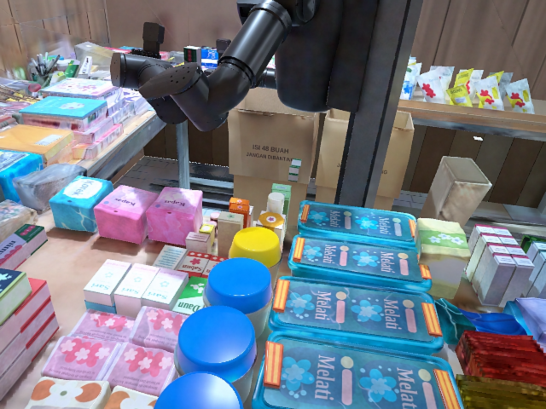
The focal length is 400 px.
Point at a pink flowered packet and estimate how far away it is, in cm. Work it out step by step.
Location: (72, 363)
Edges: (49, 356), (112, 363)
Size in the image = √((112 − 49)² + (363 − 356)²) = 63 px
Physical size ≈ 9.2 cm
Distance = focal length × physical size ÷ size in the image = 400 × 9.2 ÷ 63 = 58.4 cm
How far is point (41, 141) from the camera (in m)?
1.10
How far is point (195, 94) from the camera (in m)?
0.72
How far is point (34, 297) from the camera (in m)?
0.58
